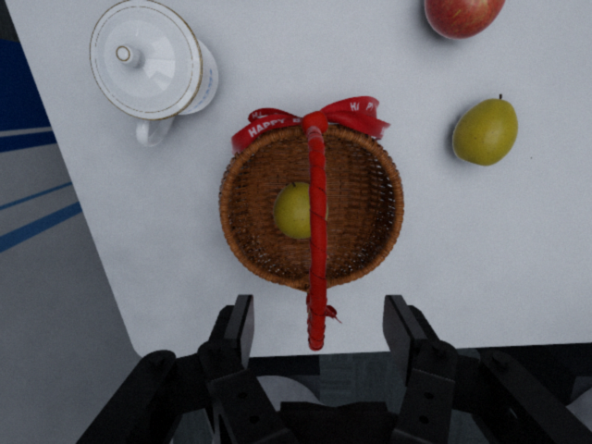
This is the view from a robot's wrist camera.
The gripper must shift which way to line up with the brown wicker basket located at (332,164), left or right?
right
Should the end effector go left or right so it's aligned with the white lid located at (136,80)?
Left.
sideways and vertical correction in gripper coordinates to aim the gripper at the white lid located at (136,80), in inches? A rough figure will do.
It's 5in to the left and 5in up.
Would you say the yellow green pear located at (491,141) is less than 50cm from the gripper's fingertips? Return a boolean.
true
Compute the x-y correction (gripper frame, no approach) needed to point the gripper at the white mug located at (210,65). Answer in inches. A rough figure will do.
Go 4in to the left and 5in up.
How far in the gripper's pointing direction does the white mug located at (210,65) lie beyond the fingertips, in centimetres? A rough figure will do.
22cm from the fingertips.
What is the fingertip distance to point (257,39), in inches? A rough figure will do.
Looks like 12in.
